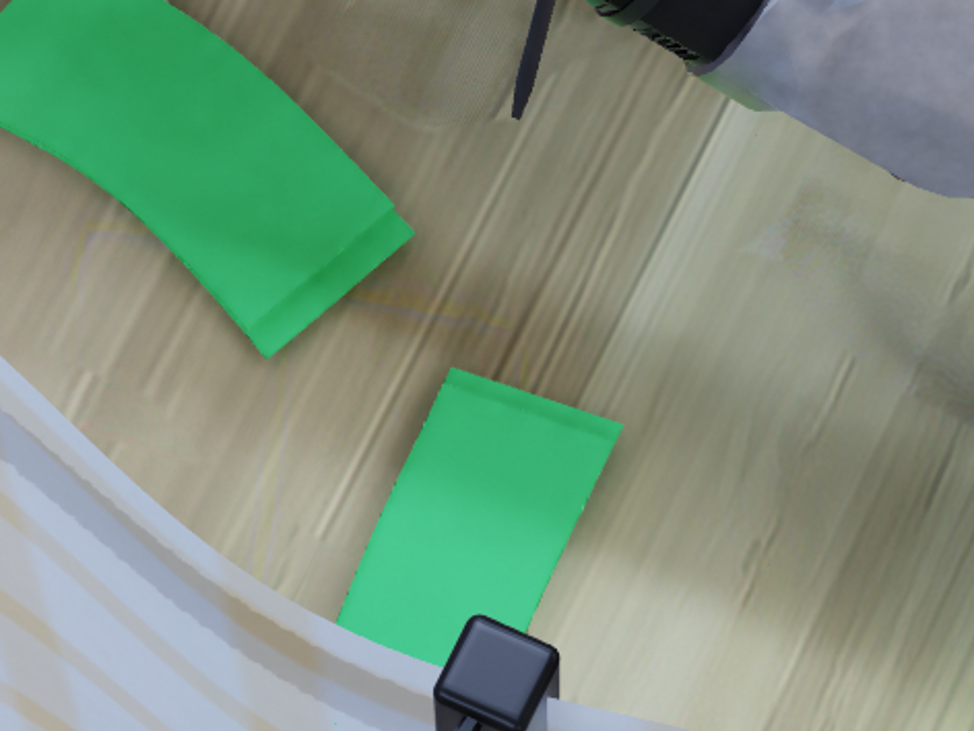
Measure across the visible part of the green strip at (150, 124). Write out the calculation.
Real size ≈ 13.9 cm
Edges: (6, 8), (353, 287)
Size in the image = √((353 - 6)² + (287 - 8)²) = 445 px
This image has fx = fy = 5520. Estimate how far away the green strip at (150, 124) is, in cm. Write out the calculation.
Depth = focal length × real size / size in the image = 5520 × 13.9 / 445 = 172.4 cm
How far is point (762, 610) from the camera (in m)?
1.606
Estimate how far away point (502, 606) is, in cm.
160.6
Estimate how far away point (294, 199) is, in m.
1.648
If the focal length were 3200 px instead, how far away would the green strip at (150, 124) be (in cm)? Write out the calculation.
Depth = focal length × real size / size in the image = 3200 × 13.9 / 445 = 100.0 cm
